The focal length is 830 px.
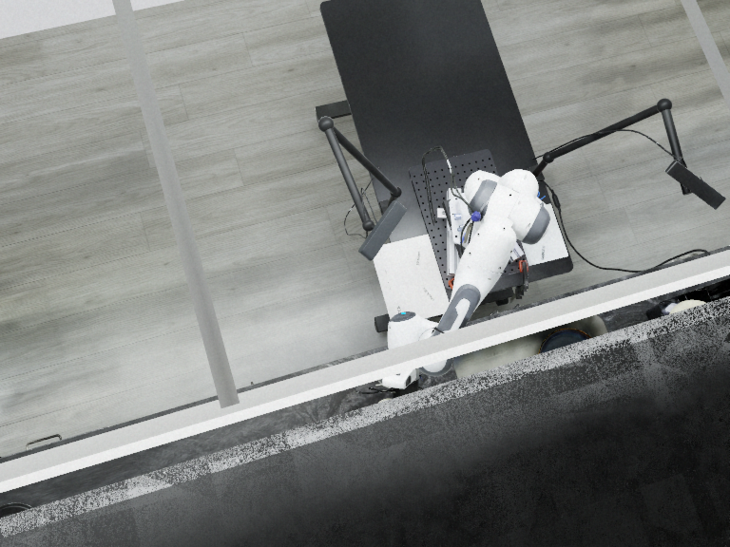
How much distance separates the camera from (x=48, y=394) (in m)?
3.306

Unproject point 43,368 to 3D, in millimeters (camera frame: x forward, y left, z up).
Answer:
(3330, 1292, -384)

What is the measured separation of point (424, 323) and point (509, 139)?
1.063m

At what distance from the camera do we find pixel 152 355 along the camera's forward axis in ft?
11.111

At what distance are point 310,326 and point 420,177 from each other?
0.921 meters

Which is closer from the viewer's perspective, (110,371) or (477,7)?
(477,7)

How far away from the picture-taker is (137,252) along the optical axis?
3.494 meters

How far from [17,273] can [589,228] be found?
2471 millimetres

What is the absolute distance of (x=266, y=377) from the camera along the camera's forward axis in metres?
3.409

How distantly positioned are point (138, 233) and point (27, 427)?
2.947 feet

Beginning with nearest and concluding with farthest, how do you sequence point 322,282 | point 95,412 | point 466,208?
point 466,208
point 95,412
point 322,282

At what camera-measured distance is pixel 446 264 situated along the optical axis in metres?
2.812

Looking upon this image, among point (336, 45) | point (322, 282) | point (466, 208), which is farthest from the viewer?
point (322, 282)

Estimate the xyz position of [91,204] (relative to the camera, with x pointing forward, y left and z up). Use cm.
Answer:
(352.9, 116.3, 29.3)

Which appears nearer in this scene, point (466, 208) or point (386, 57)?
point (466, 208)

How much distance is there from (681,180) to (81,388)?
93.56 inches

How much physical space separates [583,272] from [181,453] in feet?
6.590

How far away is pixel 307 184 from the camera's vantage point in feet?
11.970

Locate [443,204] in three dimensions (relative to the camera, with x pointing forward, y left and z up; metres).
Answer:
(2.811, -0.266, 0.234)

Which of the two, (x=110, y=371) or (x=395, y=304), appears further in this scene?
(x=110, y=371)

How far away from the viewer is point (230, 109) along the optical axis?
3.706 meters

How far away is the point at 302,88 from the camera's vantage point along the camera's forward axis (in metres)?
3.768

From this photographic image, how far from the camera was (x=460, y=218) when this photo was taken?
273.6 cm
